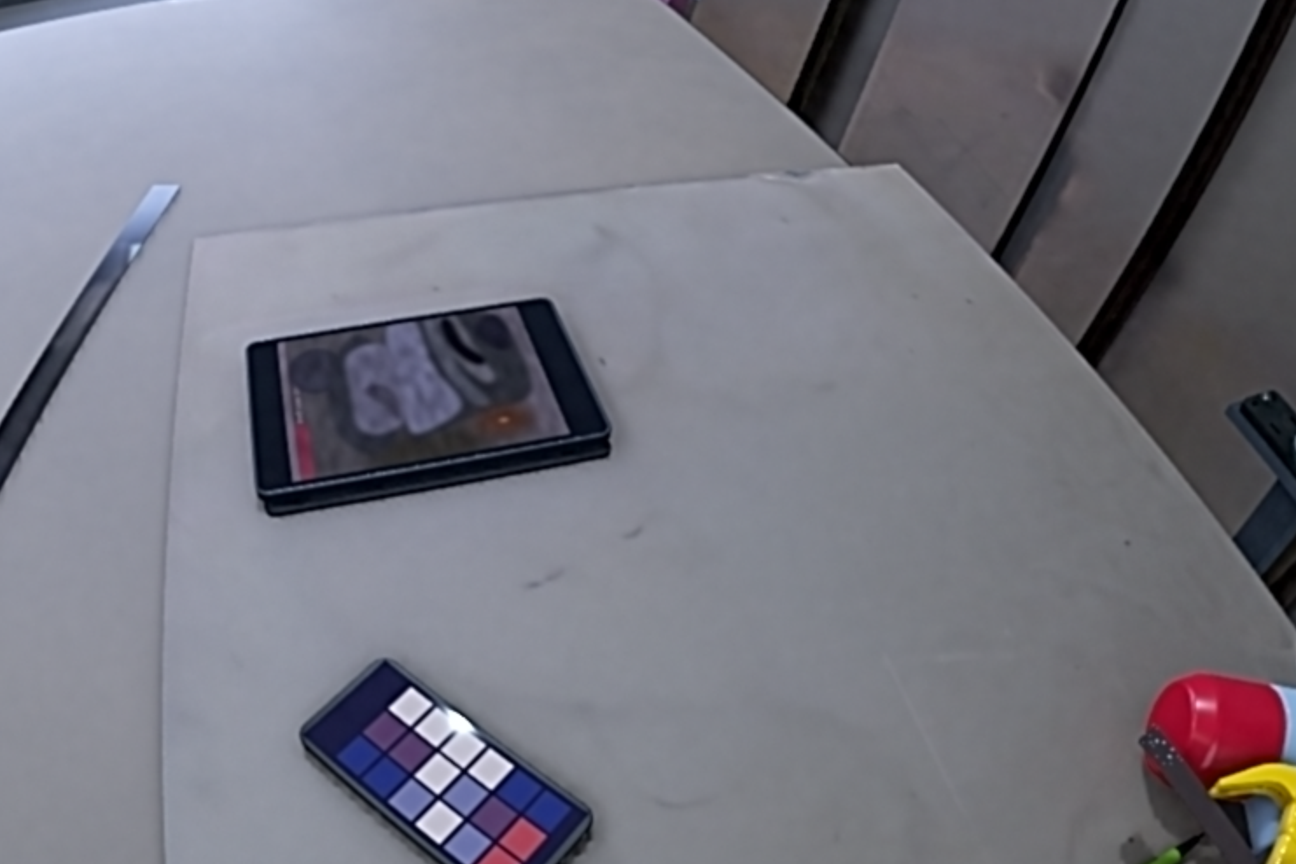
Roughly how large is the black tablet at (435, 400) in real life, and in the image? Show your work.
Real span ≈ 25.6 cm
Opposite edges: (250, 431), (587, 375)
Span in the image = sqrt((587 - 250)^2 + (431 - 375)^2) = 342 px
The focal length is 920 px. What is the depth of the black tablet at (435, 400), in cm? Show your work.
Depth = focal length * real span / span in the image = 920 * 25.6 / 342 = 68.9 cm
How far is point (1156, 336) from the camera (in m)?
1.332
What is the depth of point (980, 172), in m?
1.656
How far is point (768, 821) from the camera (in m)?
0.453
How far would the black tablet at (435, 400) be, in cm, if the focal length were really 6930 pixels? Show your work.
Depth = focal length * real span / span in the image = 6930 * 25.6 / 342 = 518.7 cm
